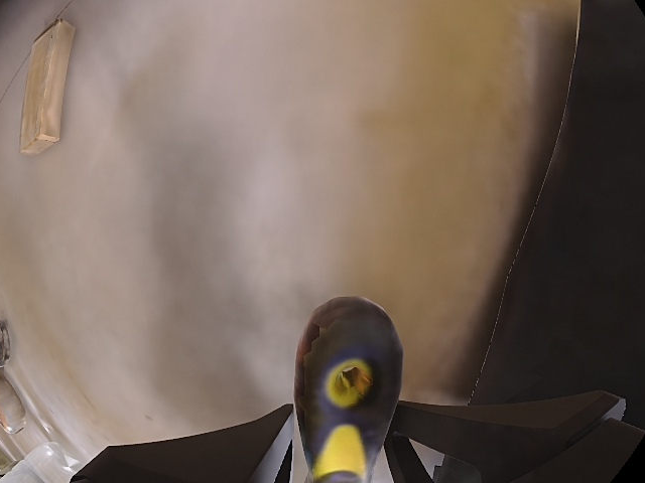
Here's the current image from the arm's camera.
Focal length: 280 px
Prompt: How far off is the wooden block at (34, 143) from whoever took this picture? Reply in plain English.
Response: The camera sees the wooden block at (34, 143) at a depth of 9.4 cm.

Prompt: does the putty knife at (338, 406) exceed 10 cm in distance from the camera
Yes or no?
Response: No

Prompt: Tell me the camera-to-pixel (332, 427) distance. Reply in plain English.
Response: Relative to the camera, pixel (332, 427) sits at a depth of 6.6 cm.

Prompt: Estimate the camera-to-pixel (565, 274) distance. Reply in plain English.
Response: Measured from the camera, pixel (565, 274) is 8.1 cm away.

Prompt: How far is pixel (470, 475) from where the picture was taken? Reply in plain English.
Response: The range from the camera to pixel (470, 475) is 7.6 cm.

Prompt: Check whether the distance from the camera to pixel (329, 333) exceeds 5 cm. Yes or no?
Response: Yes

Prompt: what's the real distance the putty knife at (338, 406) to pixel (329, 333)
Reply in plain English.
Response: The vector from the putty knife at (338, 406) to pixel (329, 333) has a length of 2.3 cm.

